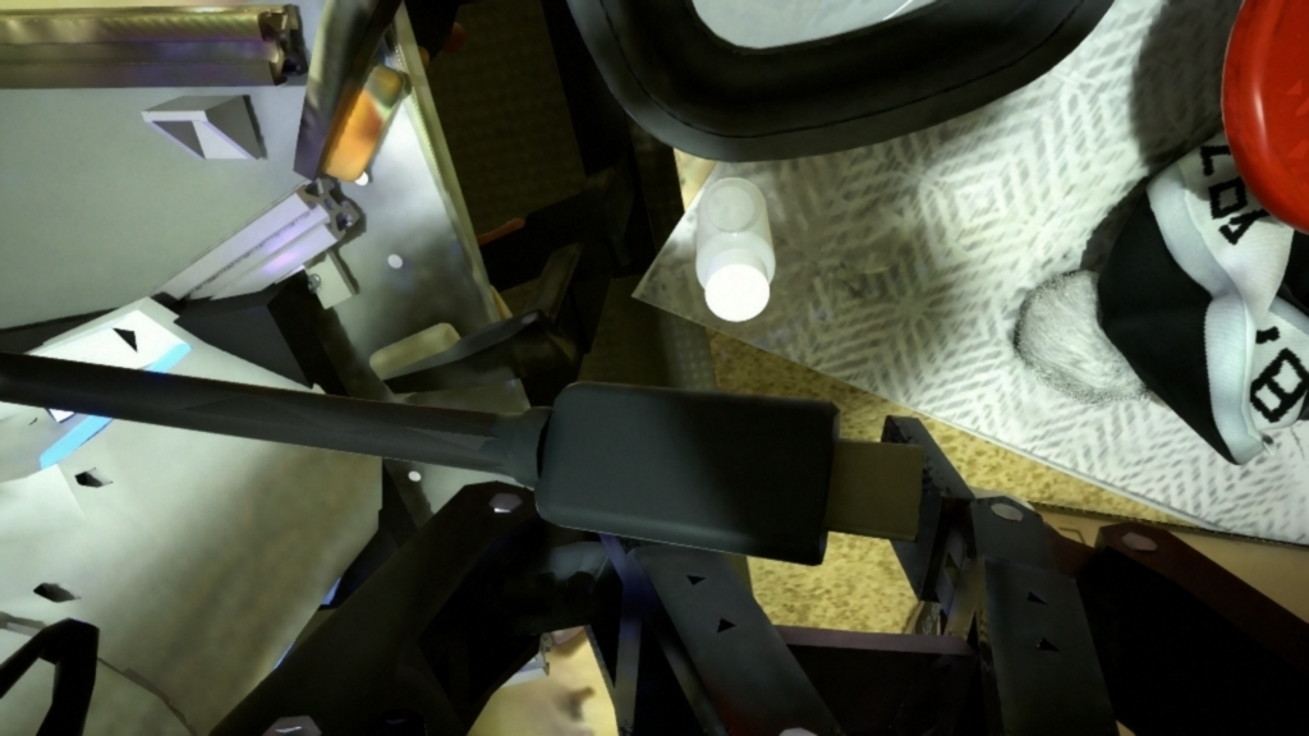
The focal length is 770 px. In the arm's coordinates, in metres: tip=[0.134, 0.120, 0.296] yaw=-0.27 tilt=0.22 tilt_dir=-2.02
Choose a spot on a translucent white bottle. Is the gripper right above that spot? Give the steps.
Translucent white bottle: pixel (735, 212)
Where the gripper would land: (734, 138)
Error right in the image ~ 0.002 m
Error up in the image ~ -0.017 m
Image right, in the arm's axes = (cos(yaw), sin(yaw)) = (cos(-0.27), sin(-0.27)) = (0.964, -0.267)
Image up, in the arm's axes = (-sin(yaw), cos(yaw)) = (0.267, 0.964)
Move = error right * image right + error up * image up = 0.002 * (0.964, -0.267) + (-0.017) * (0.267, 0.964) = (-0.003, -0.017) m
Target = tip + move = (0.134, 0.120) + (-0.003, -0.017) = (0.131, 0.103) m
Length of the move = sqrt((-0.003)**2 + (-0.017)**2) = 0.017 m
Lined up (within 0.02 m)? 0.017 < 0.02, so yes
